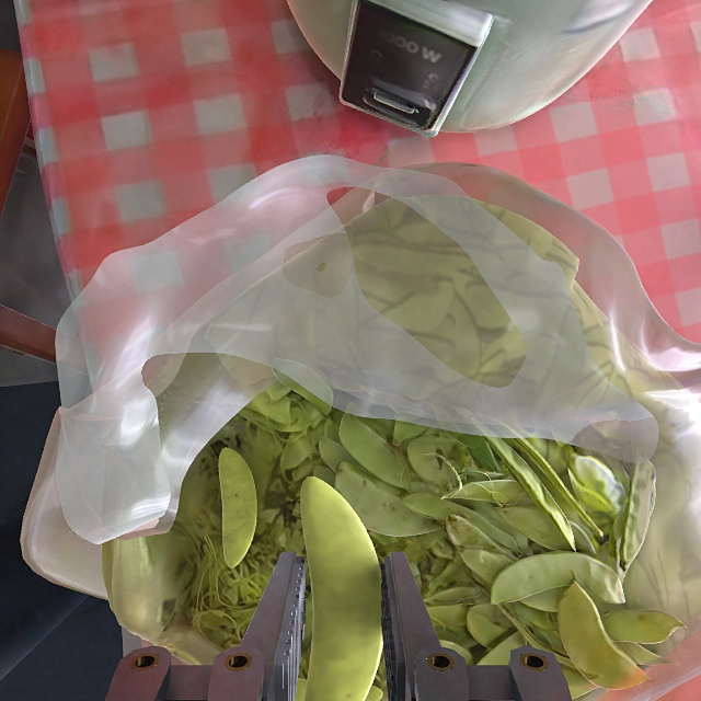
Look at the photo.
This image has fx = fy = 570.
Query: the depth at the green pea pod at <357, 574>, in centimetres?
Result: Approximately 18.0 centimetres
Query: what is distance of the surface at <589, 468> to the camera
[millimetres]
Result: Approximately 361 millimetres
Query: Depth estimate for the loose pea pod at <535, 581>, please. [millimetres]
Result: Approximately 355 millimetres
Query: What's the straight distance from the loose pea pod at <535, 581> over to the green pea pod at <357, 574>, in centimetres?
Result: Approximately 22.0 centimetres
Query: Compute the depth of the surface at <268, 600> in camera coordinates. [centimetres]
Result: Approximately 15.7 centimetres
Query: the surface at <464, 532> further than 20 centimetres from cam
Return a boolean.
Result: True
